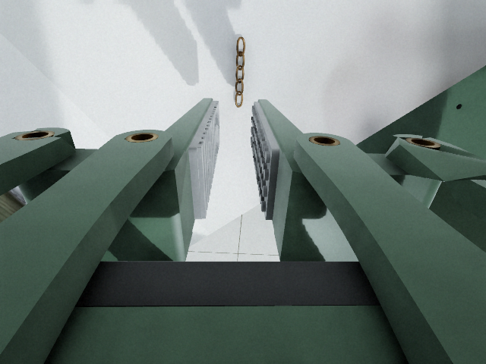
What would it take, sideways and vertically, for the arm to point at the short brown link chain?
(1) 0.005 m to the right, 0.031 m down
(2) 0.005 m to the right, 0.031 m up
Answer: (2)
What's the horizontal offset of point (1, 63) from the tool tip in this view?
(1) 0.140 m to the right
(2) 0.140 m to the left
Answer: (2)
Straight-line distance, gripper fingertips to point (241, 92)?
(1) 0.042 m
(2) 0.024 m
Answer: (1)
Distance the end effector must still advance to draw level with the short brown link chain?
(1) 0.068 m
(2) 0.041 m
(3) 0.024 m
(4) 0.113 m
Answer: (2)
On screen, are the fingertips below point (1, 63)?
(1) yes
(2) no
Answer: (1)
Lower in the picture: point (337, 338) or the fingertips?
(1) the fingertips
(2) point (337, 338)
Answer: (2)
